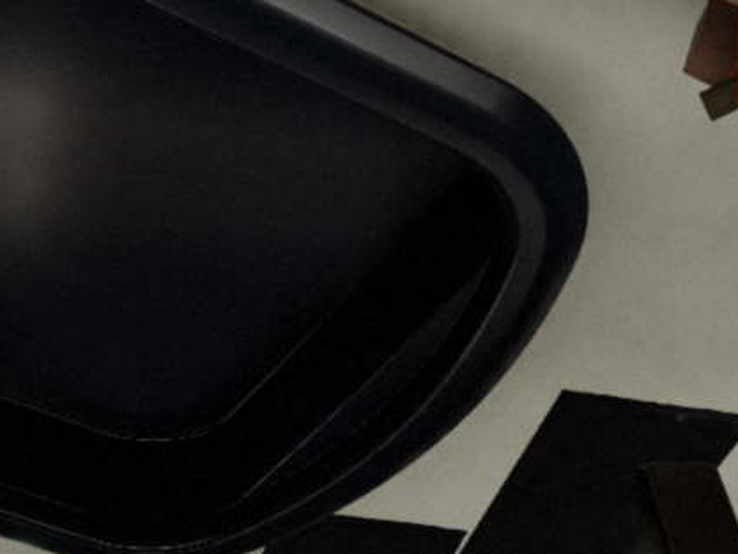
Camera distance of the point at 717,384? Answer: about 339 millimetres
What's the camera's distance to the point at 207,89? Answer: about 259 millimetres
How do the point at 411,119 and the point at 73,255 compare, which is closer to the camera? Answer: the point at 411,119
